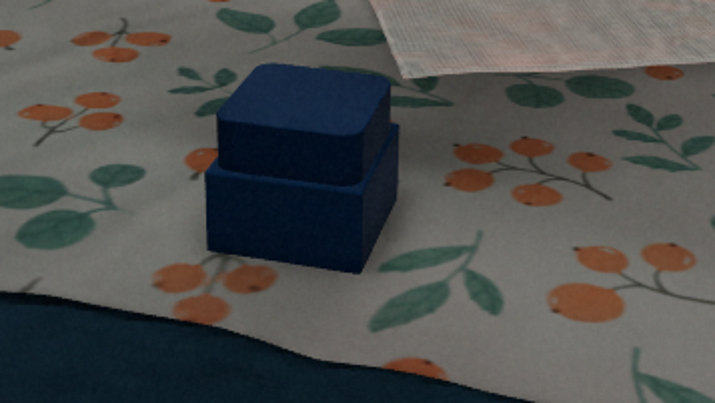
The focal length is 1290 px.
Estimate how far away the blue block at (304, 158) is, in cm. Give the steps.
Real size ≈ 8.1 cm
Edges: (288, 262), (318, 68)
Size in pixels = √((318 − 288)² + (262 − 68)²) = 196 px
Distance = focal length × real size ÷ size in pixels = 1290 × 8.1 ÷ 196 = 53.3 cm
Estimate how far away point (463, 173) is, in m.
0.583
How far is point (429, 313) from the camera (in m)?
0.480
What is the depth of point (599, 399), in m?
0.438
